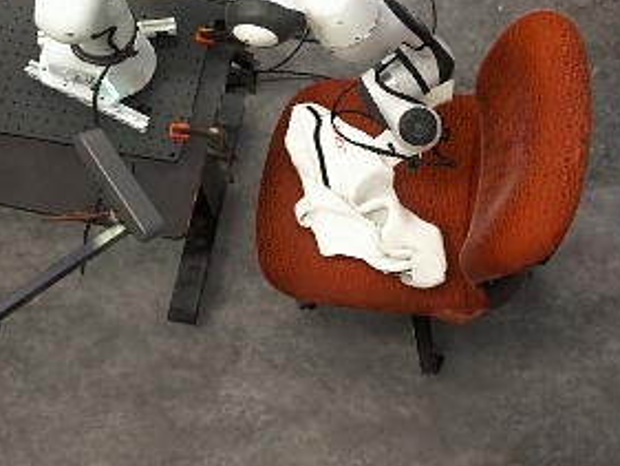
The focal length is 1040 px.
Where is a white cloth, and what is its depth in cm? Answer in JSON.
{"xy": [367, 226], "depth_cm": 212.0}
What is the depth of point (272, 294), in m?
2.610
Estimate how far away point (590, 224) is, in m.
2.645
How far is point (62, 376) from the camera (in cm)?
255.2
